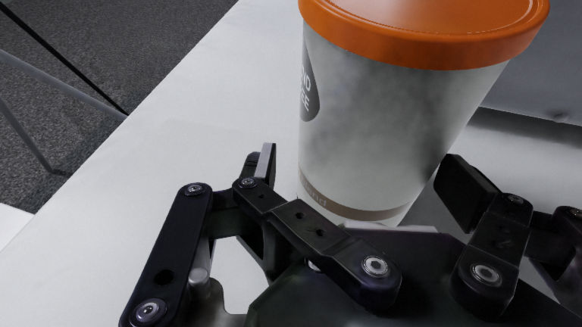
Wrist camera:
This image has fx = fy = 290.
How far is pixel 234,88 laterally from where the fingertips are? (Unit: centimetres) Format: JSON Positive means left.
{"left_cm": 9.1}
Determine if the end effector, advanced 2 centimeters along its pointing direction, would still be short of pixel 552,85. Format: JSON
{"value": true}
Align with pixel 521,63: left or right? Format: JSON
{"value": "right"}
